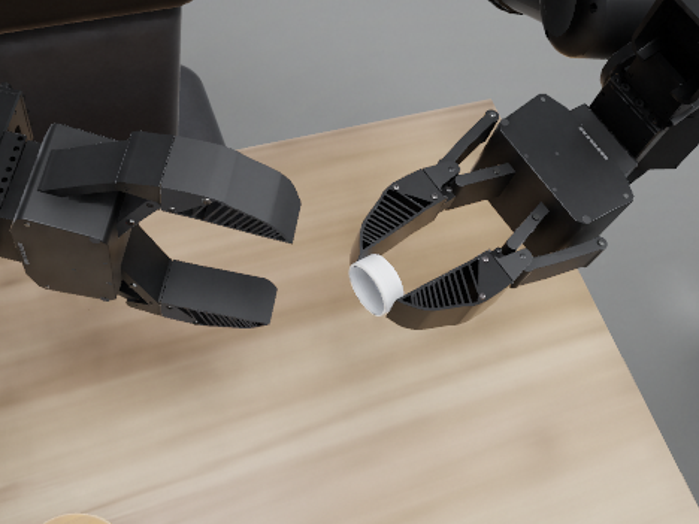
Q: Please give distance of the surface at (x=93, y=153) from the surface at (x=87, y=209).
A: 26mm
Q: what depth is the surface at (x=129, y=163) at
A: 385mm
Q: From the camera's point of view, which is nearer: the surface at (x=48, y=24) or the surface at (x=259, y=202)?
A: The surface at (x=259, y=202)
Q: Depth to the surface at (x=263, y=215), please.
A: 393mm
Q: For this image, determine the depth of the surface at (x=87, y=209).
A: 406mm
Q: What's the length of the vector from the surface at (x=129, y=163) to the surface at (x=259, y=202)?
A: 59mm
